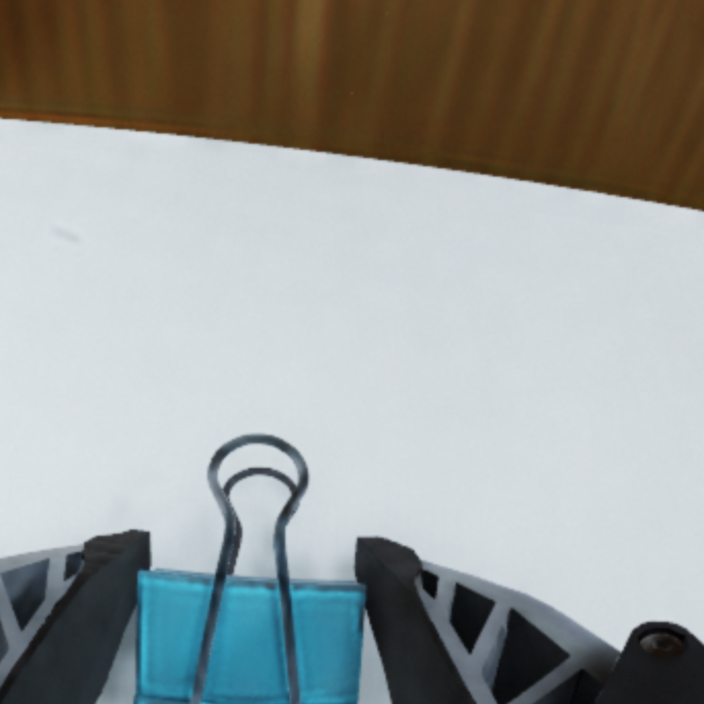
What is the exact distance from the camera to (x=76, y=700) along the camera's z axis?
0.072 m

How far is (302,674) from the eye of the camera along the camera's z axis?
0.106 m

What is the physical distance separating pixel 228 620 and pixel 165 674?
1.7 cm

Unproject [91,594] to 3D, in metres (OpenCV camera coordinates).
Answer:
(-0.037, 0.037, 0.080)

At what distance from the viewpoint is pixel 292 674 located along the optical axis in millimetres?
103

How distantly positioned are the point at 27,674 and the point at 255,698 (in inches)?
2.27

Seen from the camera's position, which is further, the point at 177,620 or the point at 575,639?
the point at 177,620

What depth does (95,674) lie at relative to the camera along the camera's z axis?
81 millimetres

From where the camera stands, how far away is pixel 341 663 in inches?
4.19

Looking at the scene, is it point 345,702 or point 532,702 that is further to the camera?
point 345,702

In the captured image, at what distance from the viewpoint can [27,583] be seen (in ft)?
0.269

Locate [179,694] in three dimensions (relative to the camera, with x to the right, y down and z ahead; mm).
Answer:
(-30, 67, 103)

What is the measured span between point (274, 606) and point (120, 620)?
28mm

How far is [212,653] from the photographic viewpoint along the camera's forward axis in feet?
0.342

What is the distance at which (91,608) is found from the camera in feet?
0.263
